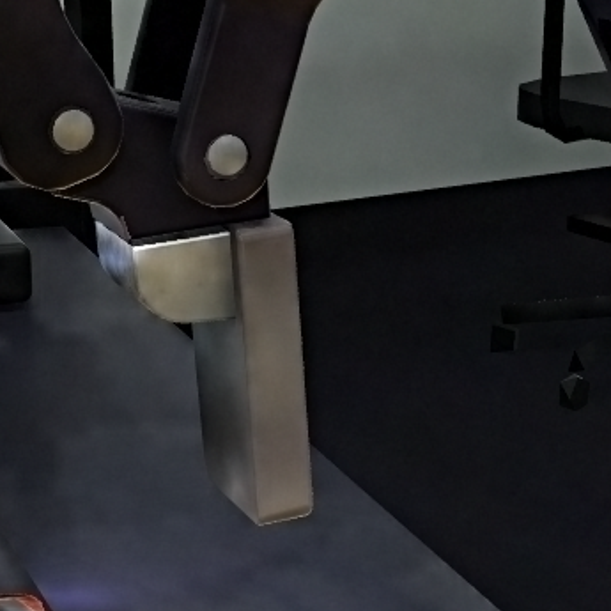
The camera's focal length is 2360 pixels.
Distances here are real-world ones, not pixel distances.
distance between point (x=300, y=362) and point (x=238, y=397): 1 centimeter
point (x=273, y=355) depth from viewpoint: 28 centimeters
point (x=300, y=362) depth value: 28 centimeters
point (x=330, y=564) range from camera: 80 centimeters
estimated depth of point (x=77, y=342): 108 centimeters
est. distance point (x=273, y=355) to point (x=330, y=564): 53 centimeters
